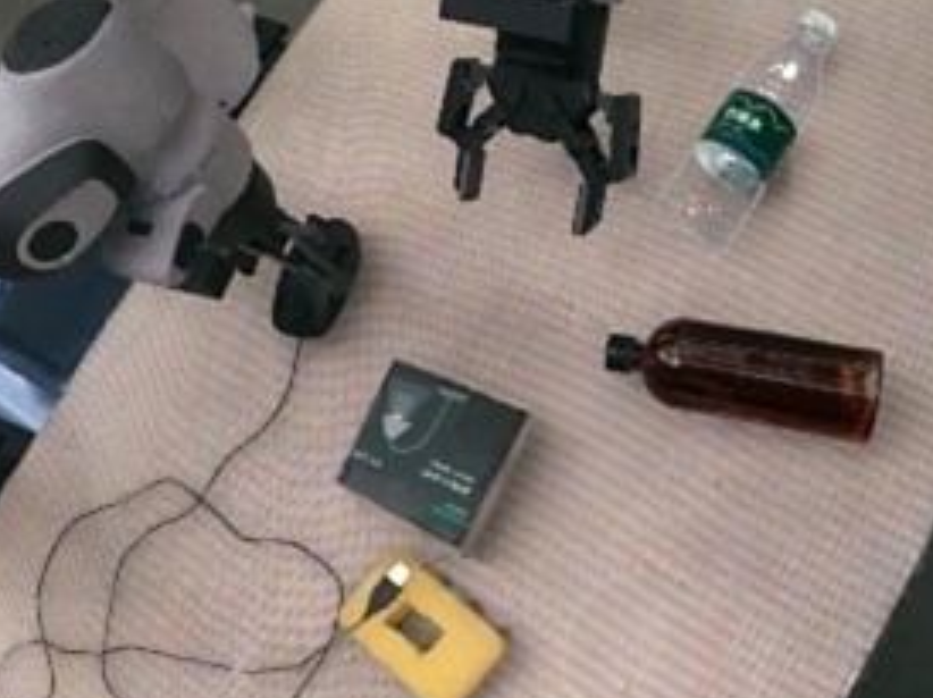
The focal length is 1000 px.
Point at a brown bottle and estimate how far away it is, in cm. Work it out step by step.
Pixel: (709, 386)
Endpoints: (747, 422), (762, 330)
Span in the image = sqrt((762 - 747)^2 + (422 - 330)^2) = 93 px
Actual span: about 6.2 cm
Depth = focal length * actual span / span in the image = 1000 * 6.2 / 93 = 66.7 cm
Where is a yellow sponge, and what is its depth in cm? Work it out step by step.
Pixel: (427, 672)
Endpoints: (389, 670), (456, 595)
Span in the image = sqrt((456 - 389)^2 + (670 - 595)^2) = 101 px
Actual span: about 7.2 cm
Depth = focal length * actual span / span in the image = 1000 * 7.2 / 101 = 71.3 cm
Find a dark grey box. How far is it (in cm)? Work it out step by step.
Pixel: (413, 478)
Endpoints: (365, 419), (503, 488)
Span in the image = sqrt((503 - 365)^2 + (488 - 419)^2) = 154 px
Actual span: about 11.0 cm
Depth = focal length * actual span / span in the image = 1000 * 11.0 / 154 = 71.4 cm
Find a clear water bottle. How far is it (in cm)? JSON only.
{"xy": [709, 188], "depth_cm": 66.2}
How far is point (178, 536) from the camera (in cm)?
83.1
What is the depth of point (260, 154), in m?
0.921
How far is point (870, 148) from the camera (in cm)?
68.4
